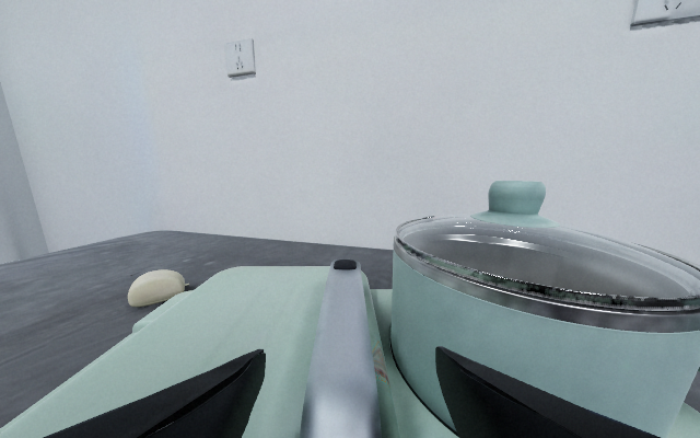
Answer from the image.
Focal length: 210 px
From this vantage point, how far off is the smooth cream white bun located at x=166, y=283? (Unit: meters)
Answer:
Roughly 0.318 m from the viewpoint.
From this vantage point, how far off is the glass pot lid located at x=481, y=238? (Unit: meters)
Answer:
Roughly 0.120 m from the viewpoint.
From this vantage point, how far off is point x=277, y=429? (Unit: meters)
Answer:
Roughly 0.085 m from the viewpoint.
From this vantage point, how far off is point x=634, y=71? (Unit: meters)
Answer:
Roughly 0.397 m from the viewpoint.
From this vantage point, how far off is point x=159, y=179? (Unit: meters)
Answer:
Roughly 0.715 m from the viewpoint.
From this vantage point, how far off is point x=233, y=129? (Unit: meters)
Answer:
Roughly 0.615 m from the viewpoint.
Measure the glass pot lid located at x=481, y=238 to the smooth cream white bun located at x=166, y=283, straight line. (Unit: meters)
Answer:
0.407 m or so.
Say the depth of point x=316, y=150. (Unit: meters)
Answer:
Somewhere near 0.569 m.
